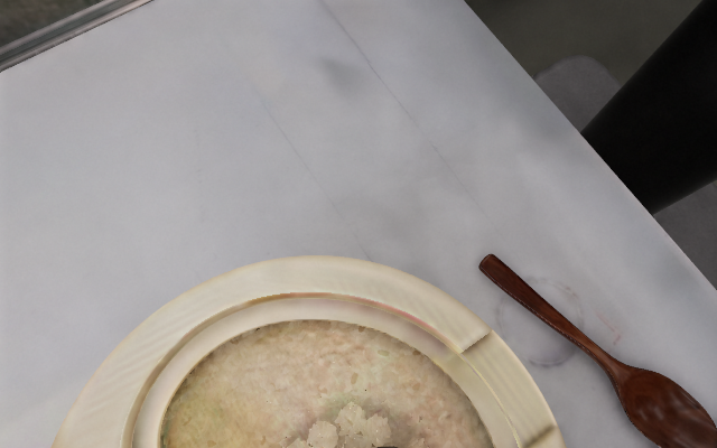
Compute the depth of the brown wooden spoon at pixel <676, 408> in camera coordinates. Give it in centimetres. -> roughly 32.4 cm
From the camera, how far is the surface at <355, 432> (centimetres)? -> roughly 19.1 cm
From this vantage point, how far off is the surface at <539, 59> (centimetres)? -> roughly 122.6 cm
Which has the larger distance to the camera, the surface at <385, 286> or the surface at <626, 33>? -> the surface at <626, 33>
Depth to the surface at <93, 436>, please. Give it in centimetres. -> roughly 17.6 cm
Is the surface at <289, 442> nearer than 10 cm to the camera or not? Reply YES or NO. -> NO
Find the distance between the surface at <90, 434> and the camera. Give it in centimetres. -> roughly 17.6 cm
